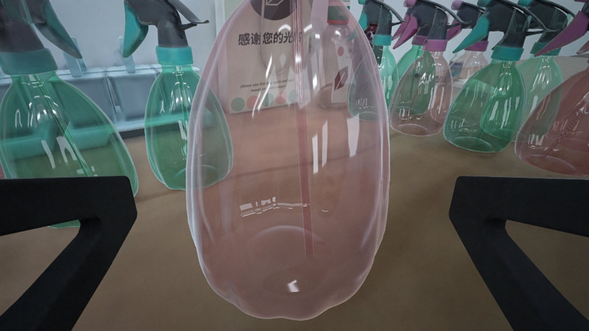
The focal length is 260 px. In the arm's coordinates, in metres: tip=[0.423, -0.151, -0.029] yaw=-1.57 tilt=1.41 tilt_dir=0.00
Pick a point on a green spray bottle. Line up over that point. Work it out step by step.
Green spray bottle: pixel (483, 105)
Spot straight below the gripper: (292, 313)
Gap right in the picture ≈ 0.244 m
Gap up in the picture ≈ 0.267 m
Picture right, in the arm's axes = (cos(yaw), sin(yaw)) = (cos(-1.57), sin(-1.57)) = (0.001, -1.000)
Picture up, in the arm's axes = (-sin(yaw), cos(yaw)) = (1.000, 0.001)
Move = gap right × picture right + gap up × picture up = 0.244 × (0.001, -1.000) + 0.267 × (1.000, 0.001) = (0.267, -0.244) m
New position = tip + move = (0.423, -0.151) + (0.267, -0.244) = (0.690, -0.395) m
Distance to move = √(0.267² + (-0.244)²) = 0.362 m
Lined up to begin with (within 0.02 m)? 0.362 ≥ 0.02, so no
